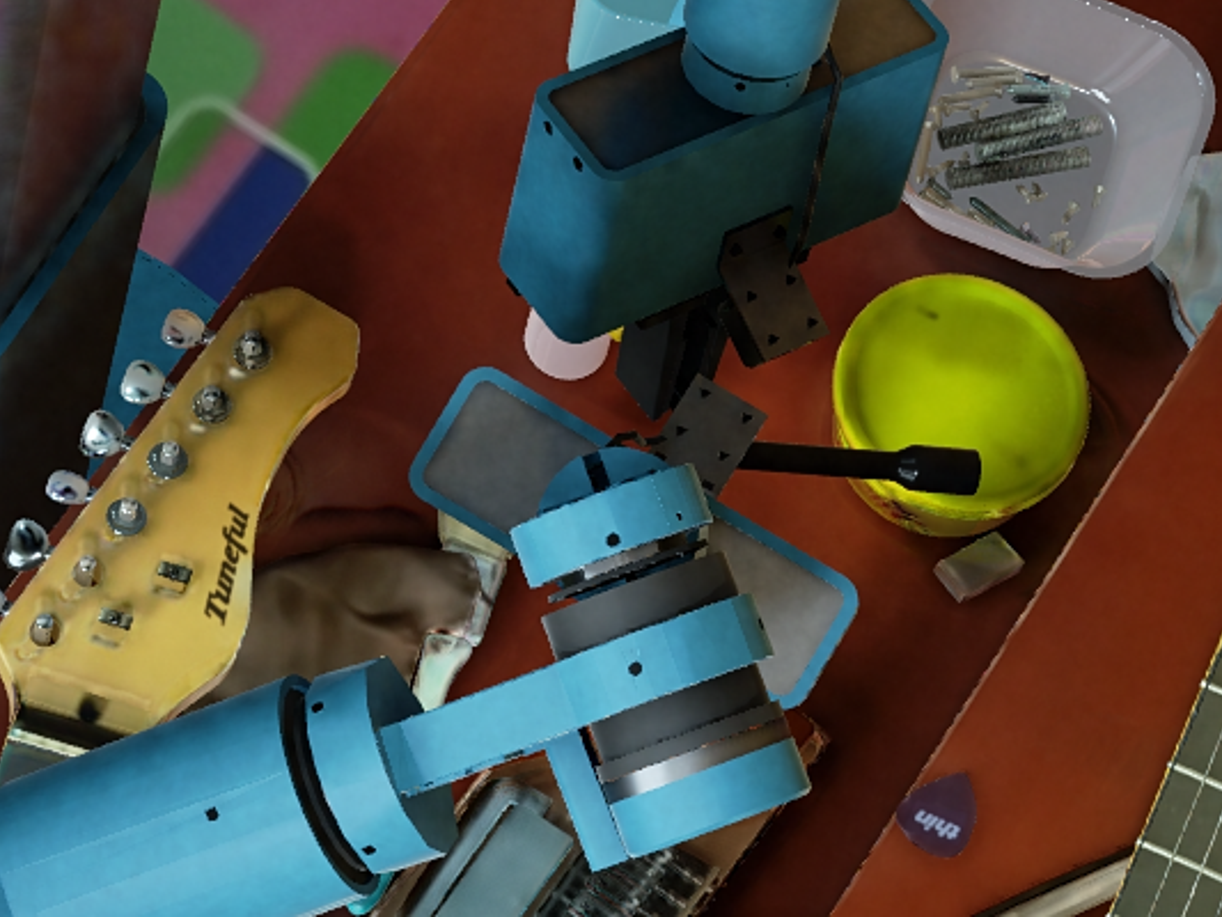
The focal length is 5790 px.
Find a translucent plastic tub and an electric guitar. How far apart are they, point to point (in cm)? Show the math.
Translucent plastic tub: at (1071, 35), depth ≈ 220.5 cm
Electric guitar: at (145, 636), depth ≈ 197.3 cm
Difference across the image ≈ 38.8 cm
Depth difference = 220.5 - 197.3 = 23.2 cm
Distance = sqrt(difference across the image^2 + depth difference^2) = sqrt(38.8^2 + 23.2^2) = 45.2 cm
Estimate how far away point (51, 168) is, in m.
2.04
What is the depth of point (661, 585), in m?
1.63
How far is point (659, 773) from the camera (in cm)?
162.9
